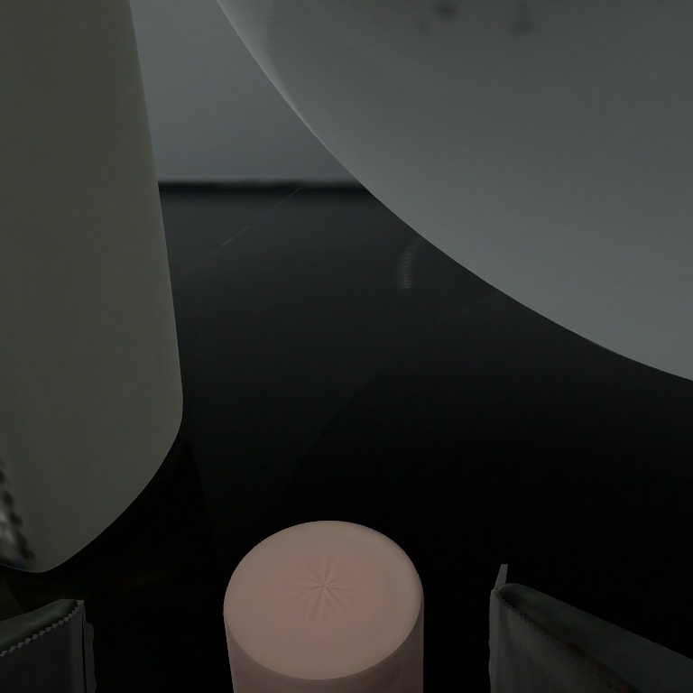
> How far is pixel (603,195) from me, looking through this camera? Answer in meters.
0.084 meters
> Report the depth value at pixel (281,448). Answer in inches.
5.1 inches
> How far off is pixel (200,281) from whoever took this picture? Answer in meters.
0.236 meters
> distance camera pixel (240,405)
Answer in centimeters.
14.6 centimeters
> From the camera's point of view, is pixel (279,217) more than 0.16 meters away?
yes
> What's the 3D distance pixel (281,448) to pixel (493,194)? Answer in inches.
2.7 inches
